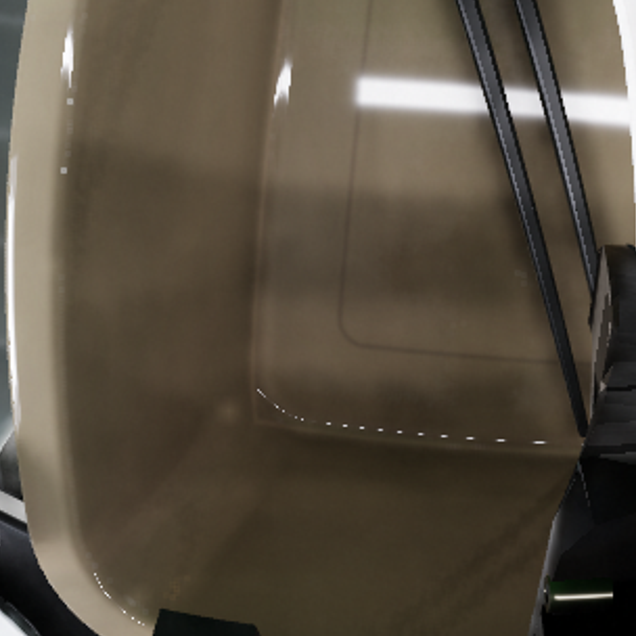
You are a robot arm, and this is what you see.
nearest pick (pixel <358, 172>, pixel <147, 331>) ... Pixel <147, 331>.
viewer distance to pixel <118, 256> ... 13.7 cm.
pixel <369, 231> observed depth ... 19.3 cm.
